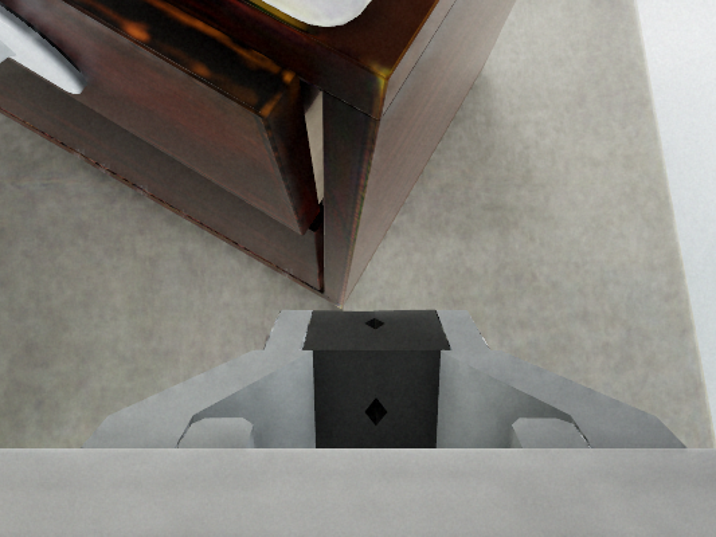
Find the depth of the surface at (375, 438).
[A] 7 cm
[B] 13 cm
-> A
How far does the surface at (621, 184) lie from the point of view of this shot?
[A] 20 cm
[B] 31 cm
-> B
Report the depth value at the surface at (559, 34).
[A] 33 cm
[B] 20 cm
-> A
